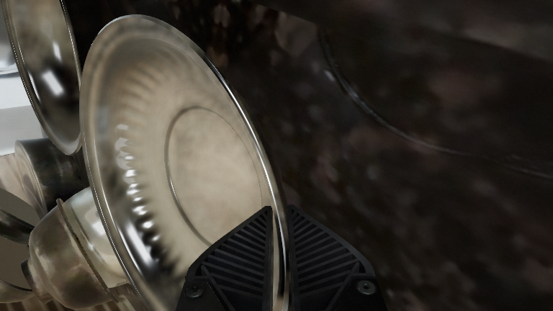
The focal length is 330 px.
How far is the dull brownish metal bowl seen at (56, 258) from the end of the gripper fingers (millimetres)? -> Approximately 350 millimeters.
